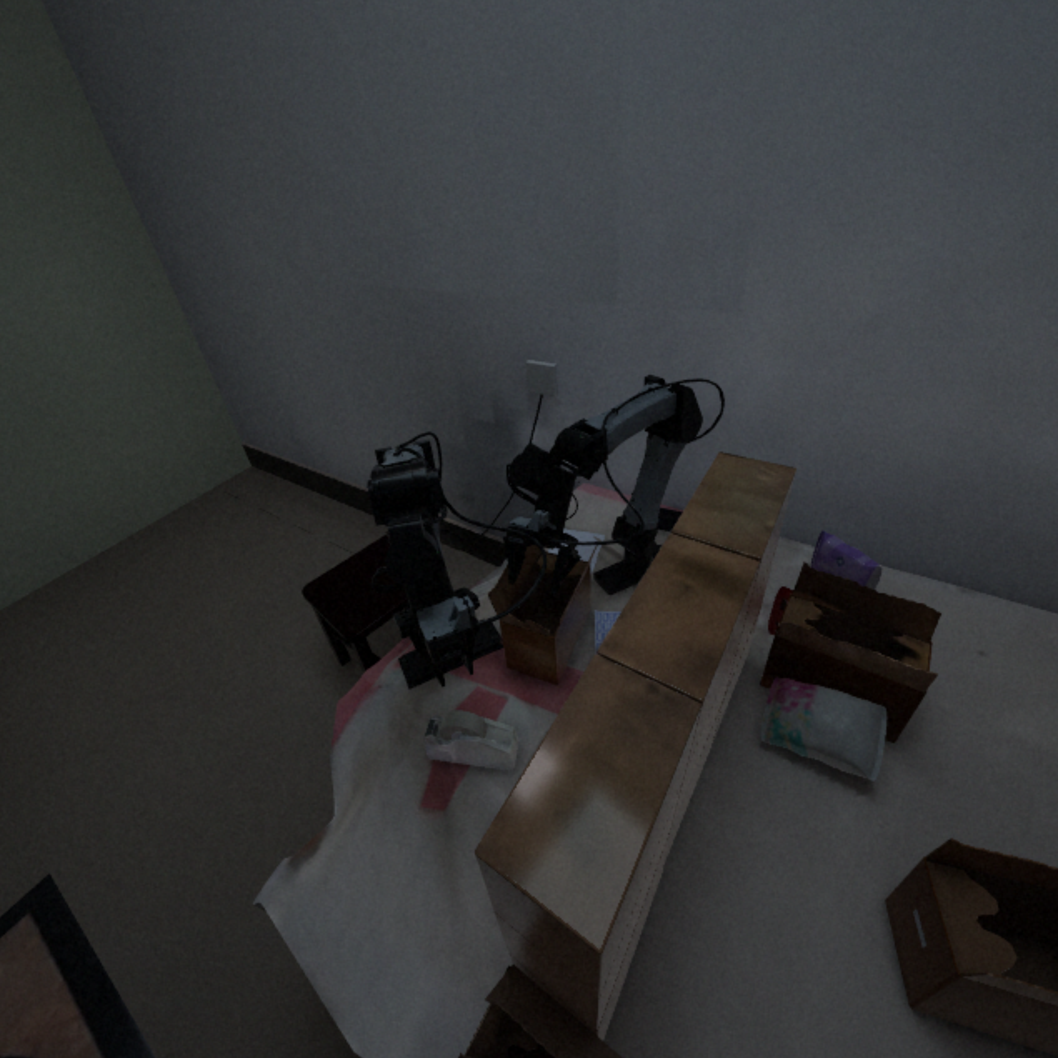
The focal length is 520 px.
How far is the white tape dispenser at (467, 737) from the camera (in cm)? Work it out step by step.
True span ≈ 15.5 cm
Edge pixels: (426, 731), (517, 745)
Apparent span = √((517 - 426)² + (745 - 731)²) = 92 px
Depth = focal length × true span / apparent span = 520 × 15.5 / 92 = 87.6 cm
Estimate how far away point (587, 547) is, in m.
1.28
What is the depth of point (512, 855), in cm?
39.7
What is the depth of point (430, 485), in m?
0.63
